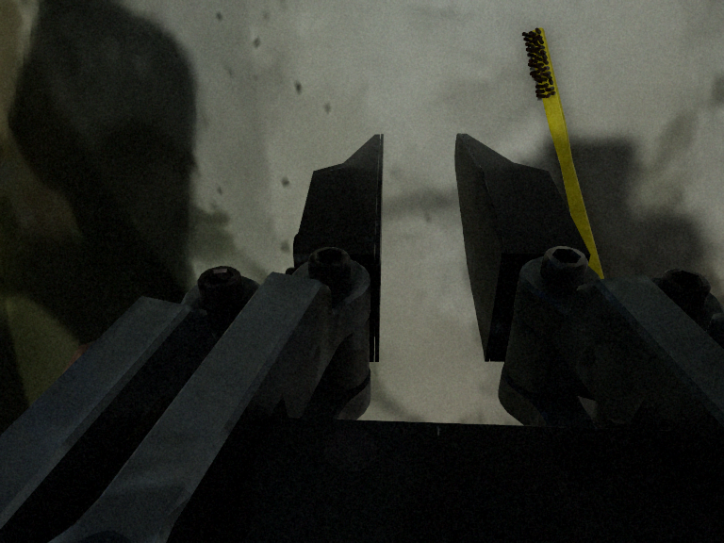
Of the pair the yellow brush at (571, 189) and the spot at (590, 509), the one farther out is the yellow brush at (571, 189).
Of the pair the spot at (521, 179) and the spot at (343, 349), the one farther out is the spot at (521, 179).
Of the pair the spot at (351, 402) and the spot at (474, 190), the one farther out is the spot at (474, 190).
Of the pair the spot at (556, 222) and the spot at (322, 342), the one farther out is the spot at (556, 222).
The spot at (590, 509) lies at a distance from the yellow brush at (571, 189) of about 352 mm.
The distance from the spot at (322, 342) to the spot at (556, 222) is 42 mm.
A straight line from the spot at (343, 349) to the spot at (474, 190) would be 44 mm long.
The vector from the spot at (351, 402) to the spot at (521, 179) has a length of 47 mm.
